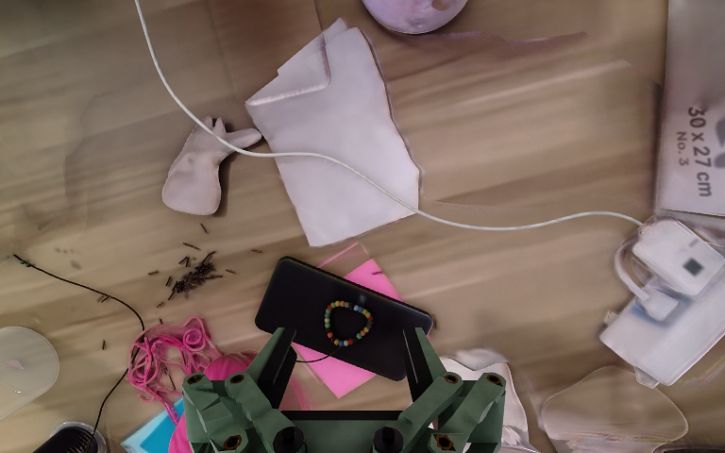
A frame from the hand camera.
**How far is the white folded sheet near (335, 71) displaced sideways from the gripper fingers? Answer in a sentence.**
That's 0.015 m left.

**what correction lines the end effector up with the white glove near (184, 191)? horizontal and vertical
Answer in a sentence.**
Go 0.147 m left and 0.098 m up.

**Figure out the three-component gripper-frame offset to the small dark tubes near (195, 275). Answer in a sentence.**
Shift 0.155 m left, 0.016 m up and 0.082 m forward.

**Camera view: the pink yarn ball near (224, 370) left or right of the gripper? Answer in a sentence.**
I'm going with left.

